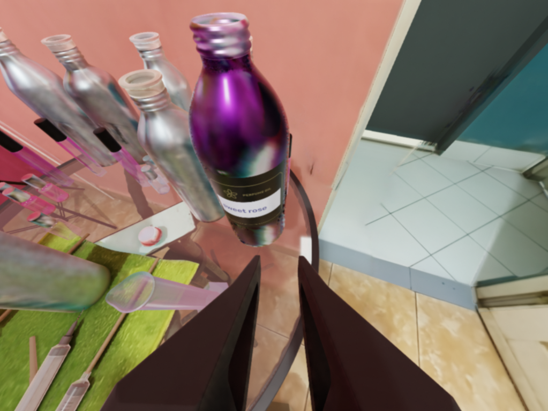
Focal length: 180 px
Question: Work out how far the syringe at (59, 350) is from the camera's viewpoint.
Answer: About 20.8 cm.

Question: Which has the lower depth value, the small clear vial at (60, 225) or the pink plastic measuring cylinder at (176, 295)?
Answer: The pink plastic measuring cylinder.

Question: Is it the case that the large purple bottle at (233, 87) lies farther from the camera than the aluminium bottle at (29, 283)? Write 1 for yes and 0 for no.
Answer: 0

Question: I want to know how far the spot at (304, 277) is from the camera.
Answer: About 8.3 cm.

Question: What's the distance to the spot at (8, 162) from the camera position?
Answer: About 103.0 cm.

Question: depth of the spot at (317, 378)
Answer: About 7.3 cm.

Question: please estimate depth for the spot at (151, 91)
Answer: About 15.7 cm.

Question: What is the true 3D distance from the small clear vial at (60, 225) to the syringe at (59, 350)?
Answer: About 17.5 cm.

